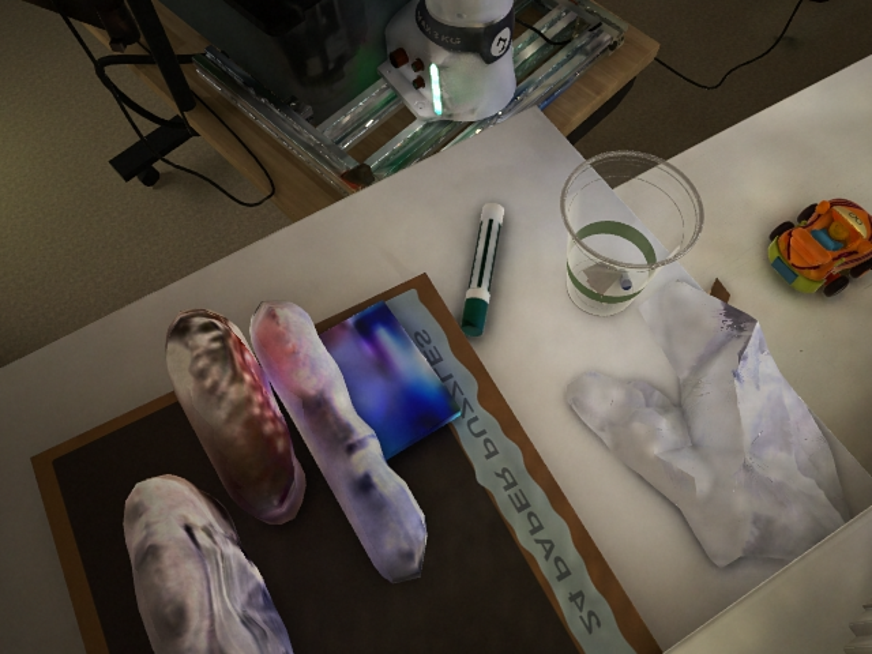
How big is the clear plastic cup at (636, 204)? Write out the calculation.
Actual size ≈ 10.2 cm
Endpoints: (566, 268), (678, 168)
Apparent size = √((678 - 566)² + (268 - 168)²) = 150 px
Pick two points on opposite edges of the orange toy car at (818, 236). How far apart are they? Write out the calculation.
Actual size ≈ 9.7 cm
Endpoints: (801, 212), (850, 280)
Apparent size = √((850 - 801)² + (280 - 212)²) = 84 px
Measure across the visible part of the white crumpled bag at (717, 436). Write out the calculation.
Actual size ≈ 12.3 cm
Endpoints: (659, 490), (783, 377)
Apparent size = √((783 - 659)² + (490 - 377)²) = 168 px
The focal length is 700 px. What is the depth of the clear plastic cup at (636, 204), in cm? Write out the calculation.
Depth = focal length · actual size / apparent size = 700 · 10.2 / 150 = 47.6 cm
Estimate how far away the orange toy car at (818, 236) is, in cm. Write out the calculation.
Depth = focal length · actual size / apparent size = 700 · 9.7 / 84 = 80.8 cm
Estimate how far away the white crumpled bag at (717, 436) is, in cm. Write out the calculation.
Depth = focal length · actual size / apparent size = 700 · 12.3 / 168 = 51.2 cm
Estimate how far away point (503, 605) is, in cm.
40.8
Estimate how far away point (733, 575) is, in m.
0.46
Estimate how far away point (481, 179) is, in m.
0.61
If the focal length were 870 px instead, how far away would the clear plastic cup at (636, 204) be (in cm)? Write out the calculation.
Depth = focal length · actual size / apparent size = 870 · 10.2 / 150 = 59.2 cm
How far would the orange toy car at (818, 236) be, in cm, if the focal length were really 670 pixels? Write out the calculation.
Depth = focal length · actual size / apparent size = 670 · 9.7 / 84 = 77.4 cm
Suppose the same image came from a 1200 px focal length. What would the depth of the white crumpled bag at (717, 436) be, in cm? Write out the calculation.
Depth = focal length · actual size / apparent size = 1200 · 12.3 / 168 = 87.9 cm
